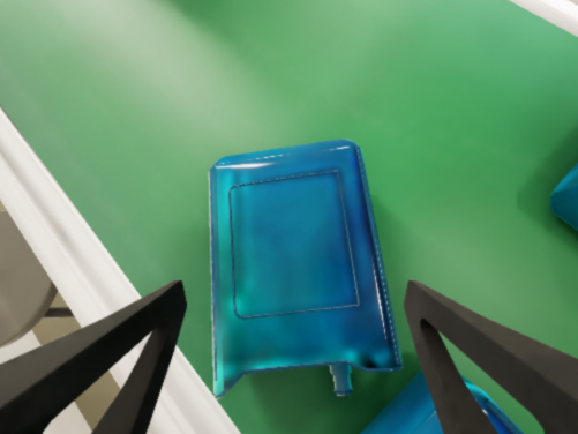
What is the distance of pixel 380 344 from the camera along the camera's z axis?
12.6cm

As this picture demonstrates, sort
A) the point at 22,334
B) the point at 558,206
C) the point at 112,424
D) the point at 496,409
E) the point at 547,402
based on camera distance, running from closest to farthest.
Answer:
the point at 547,402
the point at 112,424
the point at 496,409
the point at 558,206
the point at 22,334

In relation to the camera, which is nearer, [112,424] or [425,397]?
[112,424]

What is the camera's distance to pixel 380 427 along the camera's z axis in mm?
145

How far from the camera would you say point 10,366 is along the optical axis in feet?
0.19

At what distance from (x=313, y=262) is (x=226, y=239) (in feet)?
0.15

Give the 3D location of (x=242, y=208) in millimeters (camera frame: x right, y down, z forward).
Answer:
(-24, -5, 149)

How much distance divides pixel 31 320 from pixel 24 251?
0.16 m

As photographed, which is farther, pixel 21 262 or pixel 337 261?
pixel 21 262

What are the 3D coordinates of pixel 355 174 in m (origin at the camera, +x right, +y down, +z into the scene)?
(0.036, -0.023, 0.143)

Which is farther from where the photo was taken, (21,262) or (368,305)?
(21,262)

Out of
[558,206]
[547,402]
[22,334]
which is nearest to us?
[547,402]

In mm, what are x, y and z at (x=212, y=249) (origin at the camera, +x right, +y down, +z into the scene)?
(-39, 17, 147)

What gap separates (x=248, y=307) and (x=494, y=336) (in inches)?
3.95

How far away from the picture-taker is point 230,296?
14.0 cm

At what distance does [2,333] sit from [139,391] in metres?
0.84

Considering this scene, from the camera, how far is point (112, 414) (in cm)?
8.7

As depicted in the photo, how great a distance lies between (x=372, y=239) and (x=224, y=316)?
82 millimetres

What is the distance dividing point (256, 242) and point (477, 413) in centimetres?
10.5

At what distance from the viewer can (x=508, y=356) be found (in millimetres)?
61

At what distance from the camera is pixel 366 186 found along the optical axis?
142 millimetres

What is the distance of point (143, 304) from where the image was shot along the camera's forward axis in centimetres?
8.8

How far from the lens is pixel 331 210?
141 mm
